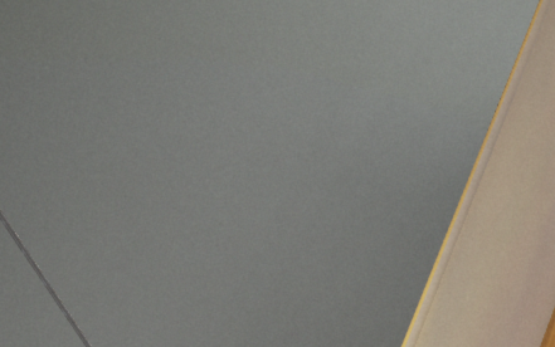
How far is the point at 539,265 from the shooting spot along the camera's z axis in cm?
296.9

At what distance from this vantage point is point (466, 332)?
8.611 ft

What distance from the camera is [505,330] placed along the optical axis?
112.73 inches

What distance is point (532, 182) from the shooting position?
9.058ft

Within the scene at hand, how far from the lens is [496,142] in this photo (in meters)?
2.49
